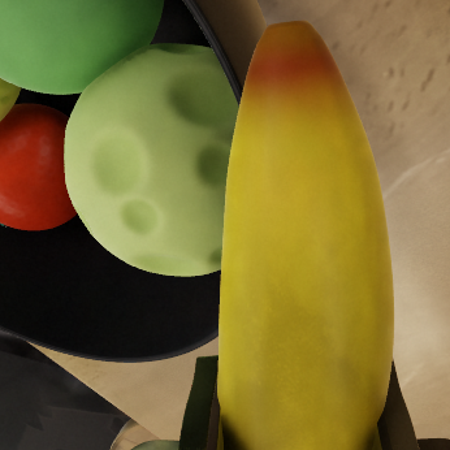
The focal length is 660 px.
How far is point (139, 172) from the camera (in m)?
0.160
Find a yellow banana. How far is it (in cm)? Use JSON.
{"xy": [288, 419], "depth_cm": 12.4}
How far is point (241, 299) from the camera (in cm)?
11.7
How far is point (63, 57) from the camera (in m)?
0.162
